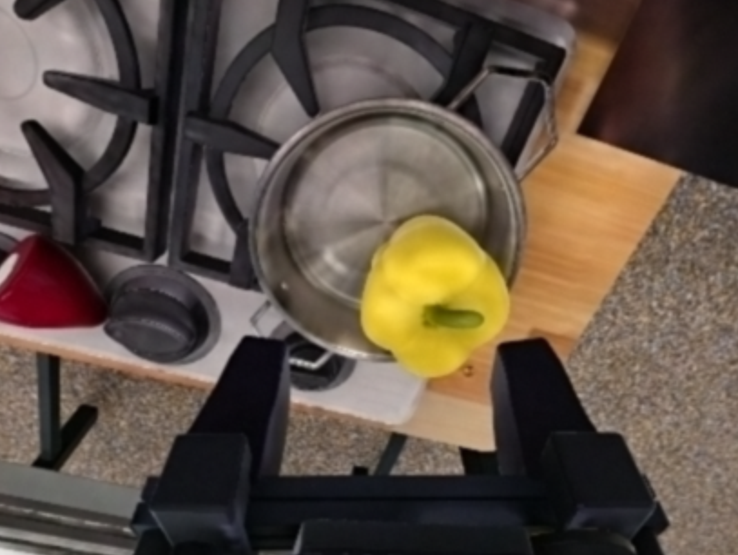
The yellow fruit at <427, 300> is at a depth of 0.152 m.
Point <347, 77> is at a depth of 0.185 m.
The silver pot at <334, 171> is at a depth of 0.185 m.
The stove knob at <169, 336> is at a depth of 0.218 m.
